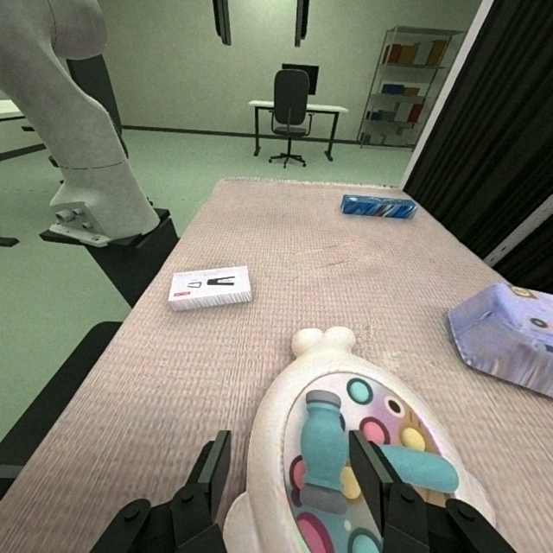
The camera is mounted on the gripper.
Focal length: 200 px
* **the white stapler box located at (222, 287) or the teal toy hammer located at (324, 409) nearest fingertips:** The teal toy hammer
* **TCP correction for the spot at (246, 494):** Left by 3.4 centimetres; down by 7.6 centimetres
* **tip-to-spot at (270, 481) offset:** Left by 1.4 centimetres; down by 5.4 centimetres; forward by 3.6 centimetres
* **fingertip approach offset of the spot at (270, 505):** 2.9 centimetres
